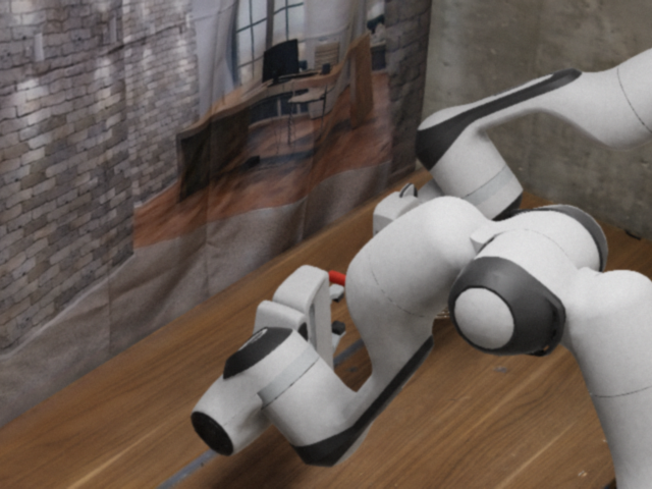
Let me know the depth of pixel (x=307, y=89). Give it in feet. It's 8.7 ft away.
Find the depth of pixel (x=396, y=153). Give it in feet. 9.6 ft or so.
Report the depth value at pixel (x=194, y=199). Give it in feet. 8.3 ft from the camera.
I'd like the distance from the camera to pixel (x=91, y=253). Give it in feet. That's 7.9 ft.
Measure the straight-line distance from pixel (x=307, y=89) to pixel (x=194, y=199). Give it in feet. About 0.9 ft, straight-line.
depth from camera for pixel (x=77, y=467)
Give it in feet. Around 7.4 ft.
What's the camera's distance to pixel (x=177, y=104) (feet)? That's 8.0 ft.
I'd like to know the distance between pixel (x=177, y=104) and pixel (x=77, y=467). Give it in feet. About 1.9 ft, straight-line.
